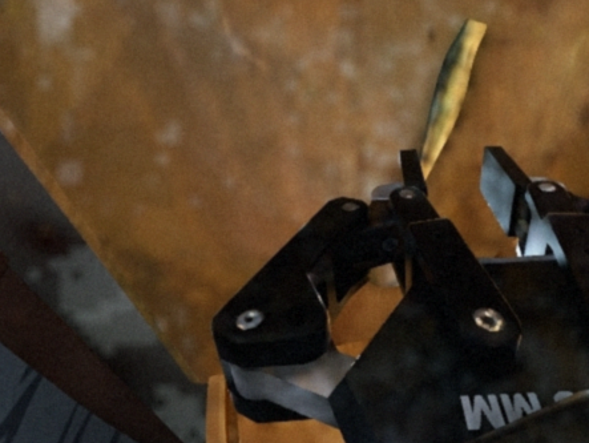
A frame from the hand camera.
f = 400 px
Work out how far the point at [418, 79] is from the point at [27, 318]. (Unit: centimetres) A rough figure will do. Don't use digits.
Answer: One hundred forty centimetres.
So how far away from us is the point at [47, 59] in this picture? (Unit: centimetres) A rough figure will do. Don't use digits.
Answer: Twenty centimetres.
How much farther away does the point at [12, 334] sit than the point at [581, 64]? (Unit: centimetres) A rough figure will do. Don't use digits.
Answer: One hundred five centimetres.
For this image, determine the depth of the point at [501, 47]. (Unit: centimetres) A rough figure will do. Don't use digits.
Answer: Twenty centimetres.
